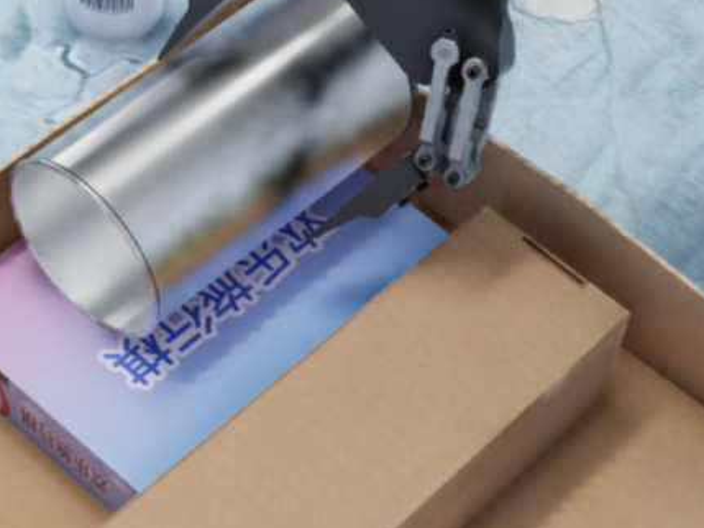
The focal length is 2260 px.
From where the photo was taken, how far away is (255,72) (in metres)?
0.894

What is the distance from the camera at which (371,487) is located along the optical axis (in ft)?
2.781

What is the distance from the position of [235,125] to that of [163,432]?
12.3 cm

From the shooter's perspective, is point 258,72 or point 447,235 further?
point 447,235

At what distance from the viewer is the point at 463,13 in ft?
2.791

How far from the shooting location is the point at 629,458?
93.9 centimetres

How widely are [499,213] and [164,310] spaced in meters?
0.150

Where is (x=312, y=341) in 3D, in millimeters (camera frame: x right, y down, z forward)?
(-16, 32, 919)

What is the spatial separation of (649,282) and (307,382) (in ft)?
0.511

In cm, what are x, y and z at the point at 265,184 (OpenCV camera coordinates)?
(-3.4, -3.1, 88.8)

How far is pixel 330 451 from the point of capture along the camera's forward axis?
856 mm

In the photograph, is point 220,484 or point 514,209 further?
point 514,209

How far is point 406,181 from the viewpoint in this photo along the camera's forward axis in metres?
0.879

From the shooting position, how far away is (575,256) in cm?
95.6

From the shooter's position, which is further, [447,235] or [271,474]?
[447,235]

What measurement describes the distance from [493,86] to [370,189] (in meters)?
0.063

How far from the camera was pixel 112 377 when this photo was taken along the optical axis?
35.43 inches
